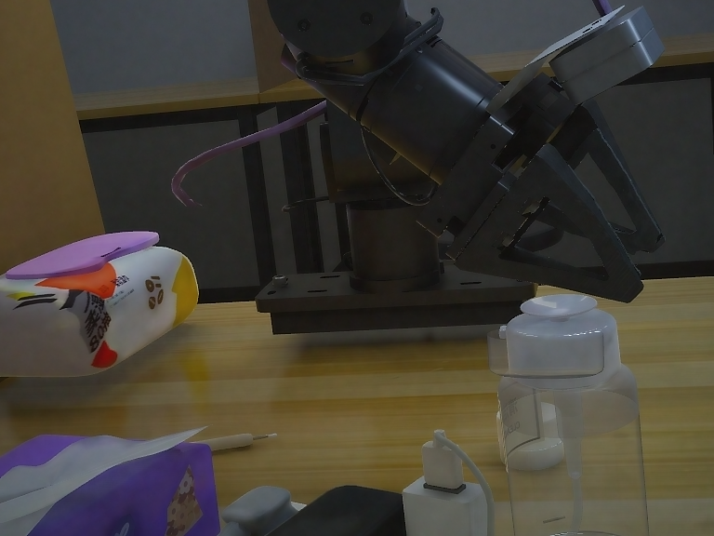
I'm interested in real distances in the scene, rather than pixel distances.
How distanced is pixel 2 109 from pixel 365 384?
367mm

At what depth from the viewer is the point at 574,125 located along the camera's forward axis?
616 millimetres

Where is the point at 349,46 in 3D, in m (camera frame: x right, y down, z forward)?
(-0.003, -0.092, 0.507)

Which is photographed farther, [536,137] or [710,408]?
[710,408]

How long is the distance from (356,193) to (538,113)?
29.0 cm

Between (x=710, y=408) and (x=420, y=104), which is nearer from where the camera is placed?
(x=420, y=104)

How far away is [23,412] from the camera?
0.820 meters

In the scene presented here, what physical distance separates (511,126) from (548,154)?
0.029 m

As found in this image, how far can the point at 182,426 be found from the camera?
2.491ft

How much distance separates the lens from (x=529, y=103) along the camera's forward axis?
574 millimetres

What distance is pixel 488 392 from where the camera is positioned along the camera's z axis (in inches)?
29.87

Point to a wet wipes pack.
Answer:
[87,284]

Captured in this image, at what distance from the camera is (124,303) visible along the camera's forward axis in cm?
85.6

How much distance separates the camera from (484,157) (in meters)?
0.546

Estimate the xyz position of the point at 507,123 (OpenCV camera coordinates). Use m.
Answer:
(0.069, -0.066, 0.560)

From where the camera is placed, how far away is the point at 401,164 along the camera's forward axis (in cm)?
81.2

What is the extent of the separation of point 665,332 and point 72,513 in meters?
0.472
